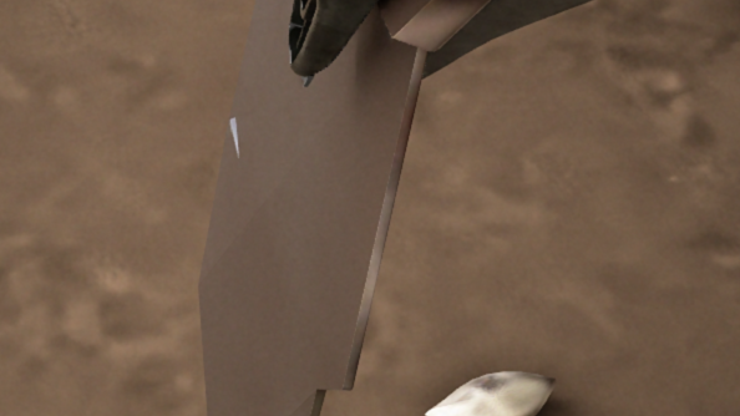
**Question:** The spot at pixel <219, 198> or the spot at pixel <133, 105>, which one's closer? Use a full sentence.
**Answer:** In the depth comparison of the spot at pixel <133, 105> and the spot at pixel <219, 198>, the closer one is the spot at pixel <219, 198>.

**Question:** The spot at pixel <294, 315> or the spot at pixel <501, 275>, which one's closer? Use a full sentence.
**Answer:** In the depth comparison of the spot at pixel <501, 275> and the spot at pixel <294, 315>, the closer one is the spot at pixel <294, 315>.

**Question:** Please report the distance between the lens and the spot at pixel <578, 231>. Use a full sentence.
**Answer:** The camera sees the spot at pixel <578, 231> at a depth of 75.3cm.

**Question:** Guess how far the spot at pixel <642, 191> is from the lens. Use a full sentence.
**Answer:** The spot at pixel <642, 191> lies at roughly 76.2cm from the camera.

